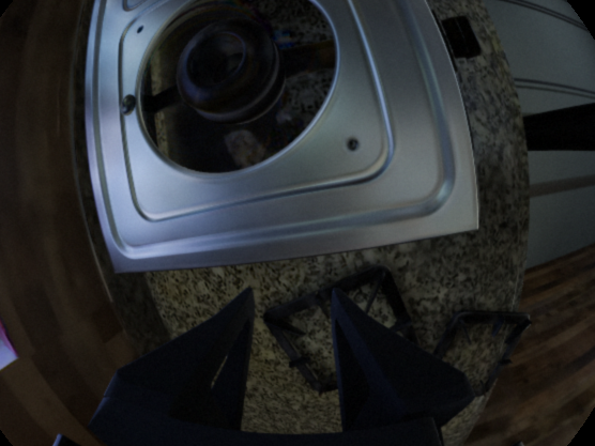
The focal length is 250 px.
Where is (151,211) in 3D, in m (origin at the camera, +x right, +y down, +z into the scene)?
(-0.118, -0.010, 0.174)

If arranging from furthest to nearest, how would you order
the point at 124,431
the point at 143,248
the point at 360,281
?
the point at 360,281 → the point at 143,248 → the point at 124,431

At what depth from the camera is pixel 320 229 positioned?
149mm

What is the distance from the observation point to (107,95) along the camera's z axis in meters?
0.157

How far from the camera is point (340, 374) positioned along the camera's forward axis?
8.5cm

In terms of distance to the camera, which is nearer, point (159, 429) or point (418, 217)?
point (159, 429)

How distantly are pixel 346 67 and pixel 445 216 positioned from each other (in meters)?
0.110

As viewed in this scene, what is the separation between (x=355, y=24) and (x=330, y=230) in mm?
137

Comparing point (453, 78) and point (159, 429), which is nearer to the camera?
point (159, 429)

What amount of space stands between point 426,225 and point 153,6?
28.7 cm

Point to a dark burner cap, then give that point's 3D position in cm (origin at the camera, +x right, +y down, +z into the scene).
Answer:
(237,94), at (-3.9, -8.4, 14.2)

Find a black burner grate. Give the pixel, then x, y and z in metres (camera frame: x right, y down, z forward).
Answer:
(367, 274), at (0.081, 0.059, 0.270)

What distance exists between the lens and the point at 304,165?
146mm

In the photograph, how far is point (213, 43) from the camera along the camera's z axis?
5.51 inches

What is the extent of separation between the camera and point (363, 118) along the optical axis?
13.4 cm

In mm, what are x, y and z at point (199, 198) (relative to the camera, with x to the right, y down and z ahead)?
(-69, -17, 163)

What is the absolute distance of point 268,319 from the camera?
0.302 m

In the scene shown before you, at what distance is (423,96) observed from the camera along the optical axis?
12.2cm

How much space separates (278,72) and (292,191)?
93 millimetres
